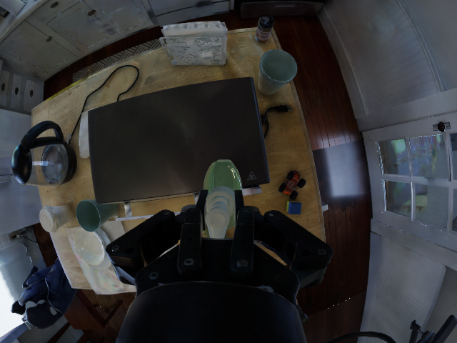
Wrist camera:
From the TCP, which is closer: the white patterned holder at <197, 46> or the black toaster oven at <206, 123>? -> The black toaster oven
What's the left-right separation from the fingertips to the paper napkins at <213, 28>? -> Left 2.8 centimeters
What's the depth to the paper napkins at <213, 28>? -> 37.1 centimeters
